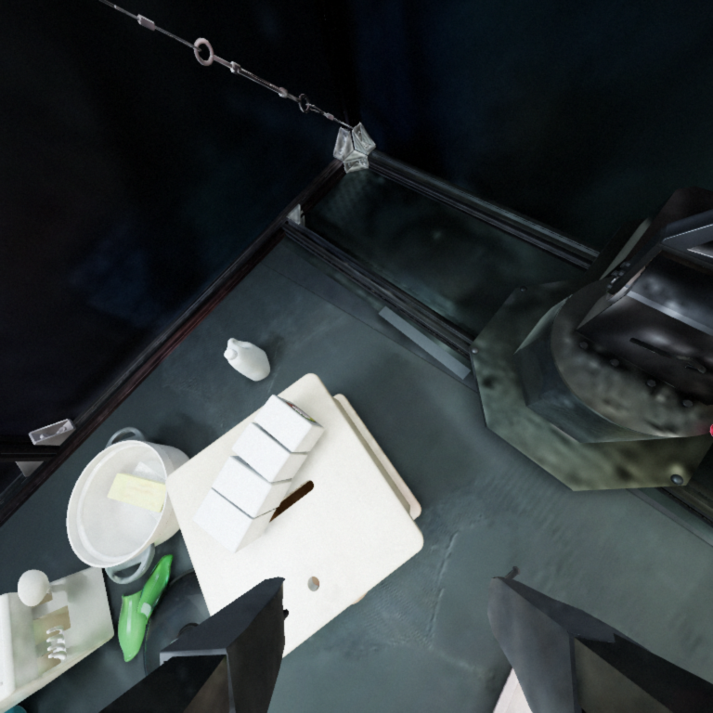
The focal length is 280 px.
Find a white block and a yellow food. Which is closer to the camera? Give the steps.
White block: pixel (216, 519), depth ~ 17.7 cm
Yellow food: pixel (155, 491), depth ~ 30.3 cm
Depths: 17.7 < 30.3
Closer to the camera: white block
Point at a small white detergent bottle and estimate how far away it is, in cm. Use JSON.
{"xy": [246, 359], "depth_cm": 32.1}
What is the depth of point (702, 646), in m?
0.22
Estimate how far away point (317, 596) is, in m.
0.18
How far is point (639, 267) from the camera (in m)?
0.16
